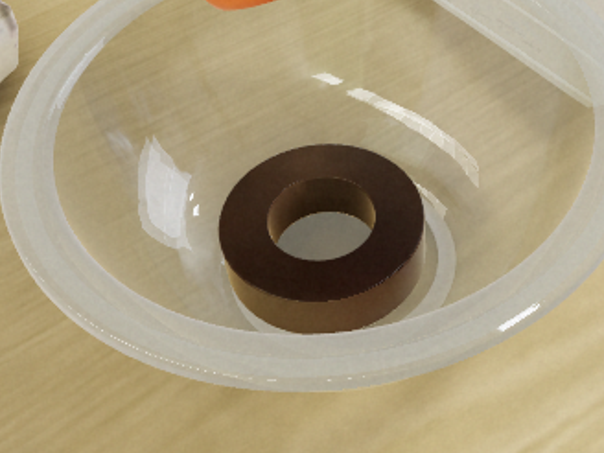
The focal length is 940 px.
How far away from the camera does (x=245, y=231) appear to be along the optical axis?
11.83 inches

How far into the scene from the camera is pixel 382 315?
0.965 feet

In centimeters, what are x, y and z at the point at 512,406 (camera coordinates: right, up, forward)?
(6.3, -5.3, 28.0)

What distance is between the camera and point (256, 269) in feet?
0.952

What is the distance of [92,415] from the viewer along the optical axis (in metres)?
0.296

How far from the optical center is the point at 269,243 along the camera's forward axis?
0.971 ft

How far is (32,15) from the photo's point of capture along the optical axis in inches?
16.82

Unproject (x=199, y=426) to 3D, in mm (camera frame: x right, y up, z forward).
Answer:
(-30, -59, 289)

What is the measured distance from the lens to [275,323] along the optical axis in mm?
296

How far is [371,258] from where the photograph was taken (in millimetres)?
288

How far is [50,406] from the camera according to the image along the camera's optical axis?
29.9 centimetres
